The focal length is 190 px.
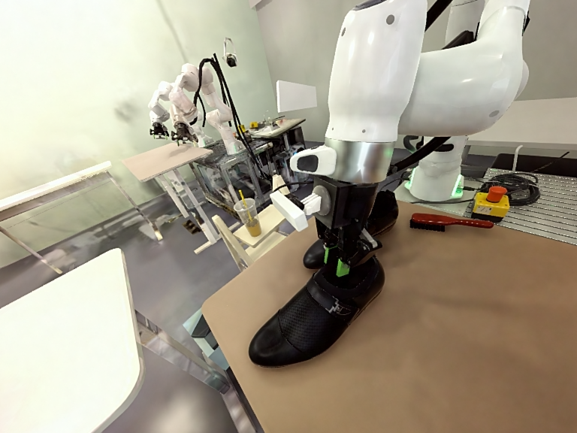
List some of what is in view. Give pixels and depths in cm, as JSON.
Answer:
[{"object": "red shoe brush", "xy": [441, 222], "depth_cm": 44.2}, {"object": "black shoe", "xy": [313, 310], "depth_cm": 29.9}, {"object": "emergency stop button", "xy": [496, 205], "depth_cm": 58.0}, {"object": "drink", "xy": [249, 211], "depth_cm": 81.7}]

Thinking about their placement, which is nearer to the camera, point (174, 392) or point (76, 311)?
point (76, 311)

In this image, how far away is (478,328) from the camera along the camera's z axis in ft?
0.97

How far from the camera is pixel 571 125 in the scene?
76.3cm

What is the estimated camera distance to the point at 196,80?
1280 mm

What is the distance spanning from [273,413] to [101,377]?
0.36 meters

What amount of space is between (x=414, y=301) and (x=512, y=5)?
40.2 centimetres

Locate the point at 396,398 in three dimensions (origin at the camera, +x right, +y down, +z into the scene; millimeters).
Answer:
(145, 244, 253)

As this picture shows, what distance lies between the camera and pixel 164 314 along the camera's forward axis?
4.769 ft

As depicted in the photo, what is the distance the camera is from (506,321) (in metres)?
0.29

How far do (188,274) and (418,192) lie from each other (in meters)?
1.86

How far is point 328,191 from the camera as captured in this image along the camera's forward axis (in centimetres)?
25.1

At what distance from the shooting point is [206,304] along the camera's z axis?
42.9 centimetres

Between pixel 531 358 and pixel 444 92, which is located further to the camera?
pixel 531 358

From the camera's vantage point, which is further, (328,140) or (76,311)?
(76,311)

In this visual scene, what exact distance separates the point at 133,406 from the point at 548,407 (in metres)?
1.63

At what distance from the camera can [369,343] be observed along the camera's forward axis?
30.7 centimetres

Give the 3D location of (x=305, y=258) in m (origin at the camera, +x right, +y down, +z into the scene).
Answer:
(0.039, 0.096, 0.435)
